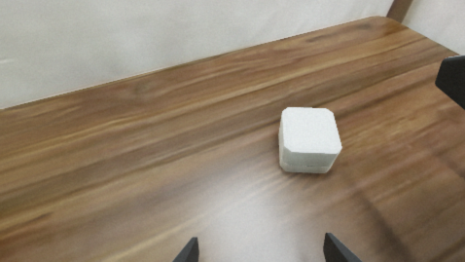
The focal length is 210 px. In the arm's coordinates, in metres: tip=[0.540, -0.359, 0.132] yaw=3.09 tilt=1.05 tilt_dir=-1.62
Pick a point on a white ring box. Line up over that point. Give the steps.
White ring box: at (308, 138)
Going straight down, the gripper lands at: (258, 256)
Gap right in the image ≈ 0.044 m
Gap up in the image ≈ 0.080 m
Image right, in the arm's axes = (cos(yaw), sin(yaw)) = (cos(3.09), sin(3.09)) = (-0.999, 0.052)
Image up, in the arm's axes = (-sin(yaw), cos(yaw)) = (-0.052, -0.999)
Move = gap right × image right + gap up × image up = 0.044 × (-0.999, 0.052) + 0.080 × (-0.052, -0.999) = (-0.048, -0.078) m
New position = tip + move = (0.540, -0.359) + (-0.048, -0.078) = (0.492, -0.437) m
Length of the move = √((-0.048)² + (-0.078)²) = 0.092 m
Lined up already (within 0.02 m)? 0.092 ≥ 0.02, so no
